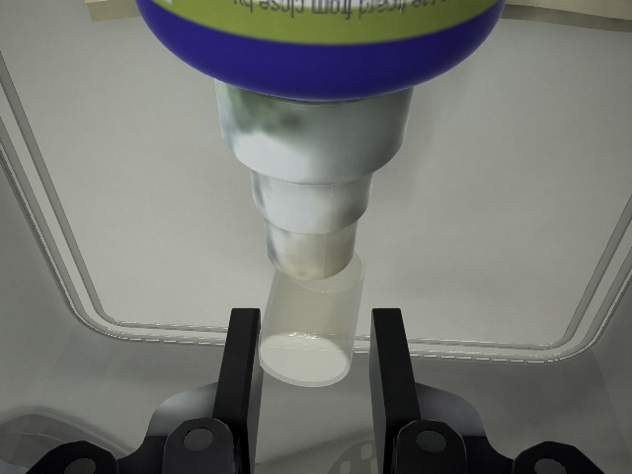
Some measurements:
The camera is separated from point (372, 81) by 71 millimetres.
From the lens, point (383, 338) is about 137 millimetres away.
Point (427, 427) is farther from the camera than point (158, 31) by 36 millimetres.
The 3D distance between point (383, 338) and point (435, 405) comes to 19 millimetres.
